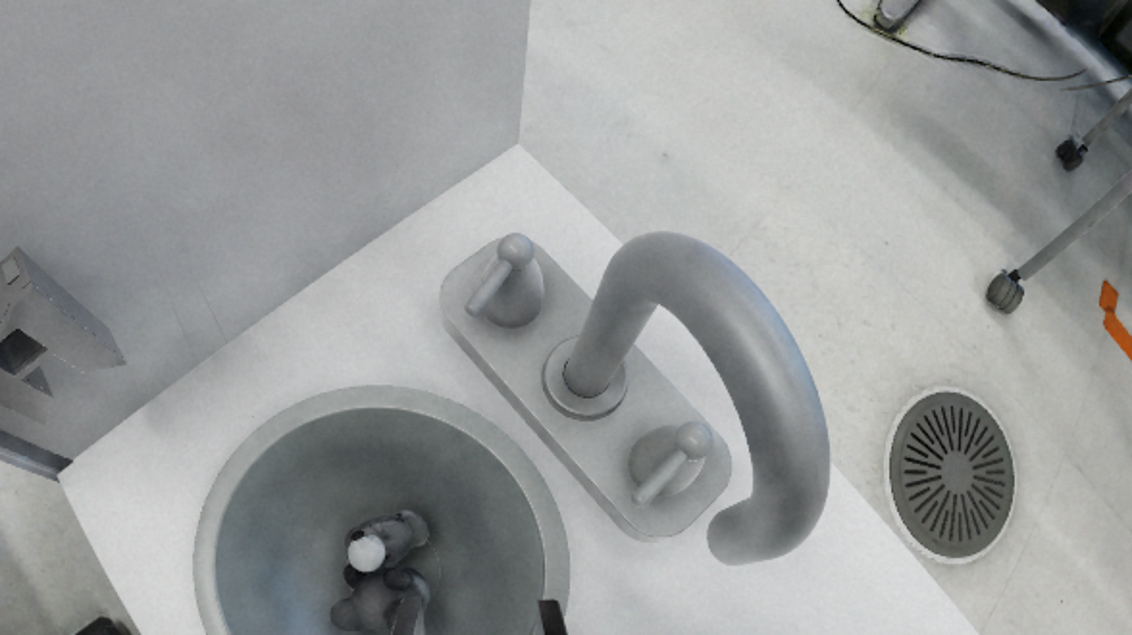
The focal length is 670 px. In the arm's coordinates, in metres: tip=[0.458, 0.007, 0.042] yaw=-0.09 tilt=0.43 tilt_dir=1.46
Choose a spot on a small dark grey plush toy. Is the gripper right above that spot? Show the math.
Small dark grey plush toy: pixel (382, 587)
Where the gripper would land: (481, 611)
Error right in the image ~ -0.047 m
Error up in the image ~ 0.011 m
Image right, in the arm's axes = (cos(yaw), sin(yaw)) = (cos(-0.09), sin(-0.09)) = (0.996, -0.090)
Image up, in the arm's axes = (-sin(yaw), cos(yaw)) = (0.090, 0.996)
Move = error right * image right + error up * image up = -0.047 * (0.996, -0.090) + 0.011 * (0.090, 0.996) = (-0.046, 0.015) m
New position = tip + move = (0.458, 0.007) + (-0.046, 0.015) = (0.412, 0.022) m
Length of the move = sqrt((-0.046)**2 + 0.015**2) = 0.048 m
Lined up (within 0.02 m)? 0.048 >= 0.02, so no
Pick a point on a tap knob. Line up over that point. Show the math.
Tap knob: pixel (509, 293)
Where the gripper would land: (481, 611)
Error right in the image ~ 0.010 m
Error up in the image ~ 0.129 m
Image right, in the arm's axes = (cos(yaw), sin(yaw)) = (cos(-0.09), sin(-0.09)) = (0.996, -0.090)
Image up, in the arm's axes = (-sin(yaw), cos(yaw)) = (0.090, 0.996)
Move = error right * image right + error up * image up = 0.010 * (0.996, -0.090) + 0.129 * (0.090, 0.996) = (0.022, 0.128) m
New position = tip + move = (0.458, 0.007) + (0.022, 0.128) = (0.480, 0.135) m
Length of the move = sqrt(0.022**2 + 0.128**2) = 0.130 m
Lined up before moving (within 0.02 m)? 0.130 >= 0.02, so no
